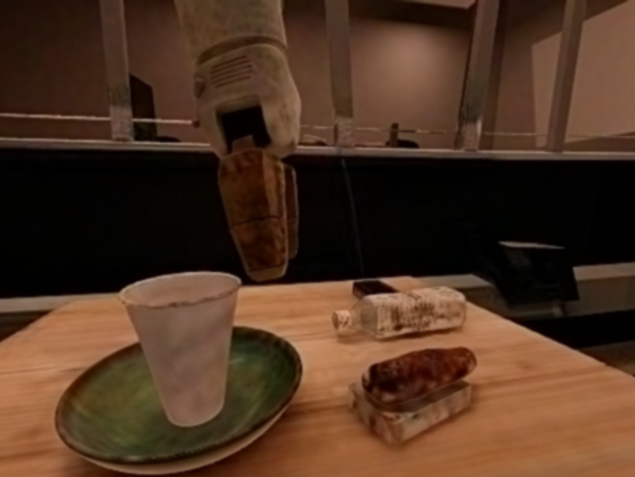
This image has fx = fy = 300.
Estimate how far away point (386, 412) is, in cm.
26.3
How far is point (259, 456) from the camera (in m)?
0.250
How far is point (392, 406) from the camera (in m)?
0.271
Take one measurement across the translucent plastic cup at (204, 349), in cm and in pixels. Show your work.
Real span ≈ 13.2 cm
Edges: (173, 273), (224, 397)
Span in pixels = √((224 − 173)² + (397 − 273)²) = 134 px
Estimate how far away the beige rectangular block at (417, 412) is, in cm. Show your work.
Real span ≈ 9.3 cm
Edges: (357, 413), (455, 412)
Span in pixels = √((455 − 357)² + (413 − 412)²) = 98 px
Depth = focal length × real span / span in pixels = 300 × 9.3 / 98 = 28.5 cm
